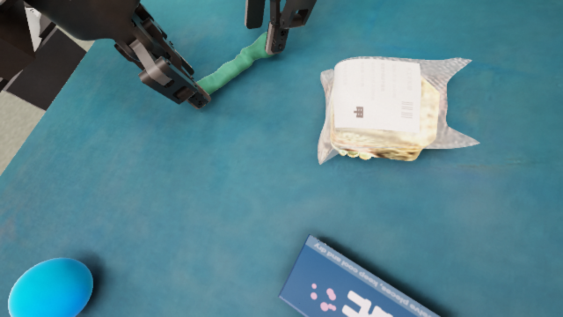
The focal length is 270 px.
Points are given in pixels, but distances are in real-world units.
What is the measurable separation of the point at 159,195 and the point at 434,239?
28.0 centimetres

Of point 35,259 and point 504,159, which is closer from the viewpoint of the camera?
point 504,159

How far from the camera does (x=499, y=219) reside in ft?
0.732

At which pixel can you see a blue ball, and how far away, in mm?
[65,284], 246 mm

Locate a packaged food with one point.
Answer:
[383, 106]

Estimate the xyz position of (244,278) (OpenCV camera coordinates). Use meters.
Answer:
(-0.034, 0.112, 0.253)

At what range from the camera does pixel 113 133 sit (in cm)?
36.0

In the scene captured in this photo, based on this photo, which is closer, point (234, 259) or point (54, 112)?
point (234, 259)

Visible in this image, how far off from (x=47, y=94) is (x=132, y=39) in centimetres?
43.8

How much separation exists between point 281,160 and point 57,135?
0.334 metres

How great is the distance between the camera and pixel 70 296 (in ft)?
0.810

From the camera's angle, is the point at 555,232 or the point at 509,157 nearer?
the point at 555,232

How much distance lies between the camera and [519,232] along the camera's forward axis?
21.7 cm

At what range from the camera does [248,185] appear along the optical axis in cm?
28.7

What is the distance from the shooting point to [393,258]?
231 mm

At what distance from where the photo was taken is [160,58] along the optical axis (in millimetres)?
215

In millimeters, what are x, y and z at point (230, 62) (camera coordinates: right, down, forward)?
(-64, -119, 336)

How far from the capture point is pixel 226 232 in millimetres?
273

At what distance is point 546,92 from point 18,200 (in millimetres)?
612
